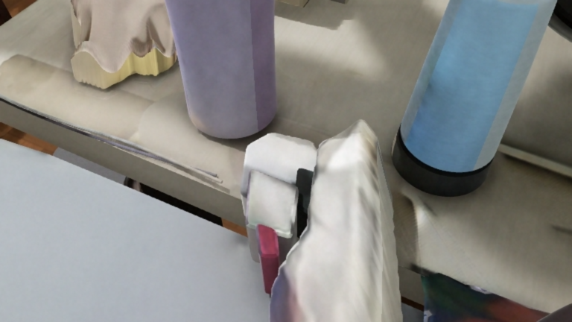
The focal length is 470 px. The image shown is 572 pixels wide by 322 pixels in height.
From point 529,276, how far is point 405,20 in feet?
0.91

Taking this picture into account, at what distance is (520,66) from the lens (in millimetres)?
255

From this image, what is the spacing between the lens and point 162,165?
0.35m

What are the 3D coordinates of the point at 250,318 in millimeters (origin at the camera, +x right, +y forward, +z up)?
(-22, 287, -96)

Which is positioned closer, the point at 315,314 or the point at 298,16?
the point at 315,314

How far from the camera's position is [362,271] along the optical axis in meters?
0.24

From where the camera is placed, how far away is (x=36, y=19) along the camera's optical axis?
0.47 m

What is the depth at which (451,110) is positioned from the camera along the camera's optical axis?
0.28m

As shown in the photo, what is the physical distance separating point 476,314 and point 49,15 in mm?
465

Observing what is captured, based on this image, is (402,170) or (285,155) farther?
(402,170)

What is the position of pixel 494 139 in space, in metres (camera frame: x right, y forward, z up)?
(0.133, 0.299, 0.014)

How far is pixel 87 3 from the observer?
1.384 ft

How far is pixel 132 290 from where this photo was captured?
0.979ft

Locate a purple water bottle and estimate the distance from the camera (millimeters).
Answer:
[244, 48], 301 millimeters

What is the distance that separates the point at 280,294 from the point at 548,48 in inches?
14.40

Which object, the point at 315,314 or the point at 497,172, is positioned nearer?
the point at 315,314

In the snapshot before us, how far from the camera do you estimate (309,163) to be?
31.1 cm

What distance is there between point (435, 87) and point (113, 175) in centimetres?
114.2
